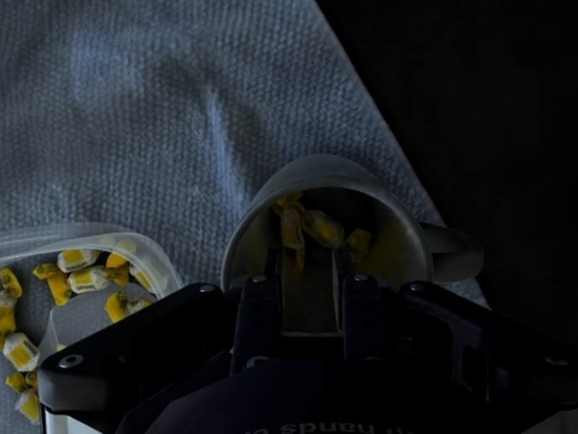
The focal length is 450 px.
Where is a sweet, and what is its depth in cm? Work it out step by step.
Location: (319, 231)
Opposite edges: (301, 220), (367, 249)
Apparent size = √((367 − 301)² + (249 − 220)²) = 72 px
Actual size ≈ 4.4 cm
Depth = focal length × actual size / apparent size = 450 × 4.4 / 72 = 27.5 cm
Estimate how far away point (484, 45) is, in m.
0.28
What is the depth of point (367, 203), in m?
0.28
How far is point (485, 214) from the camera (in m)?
0.29
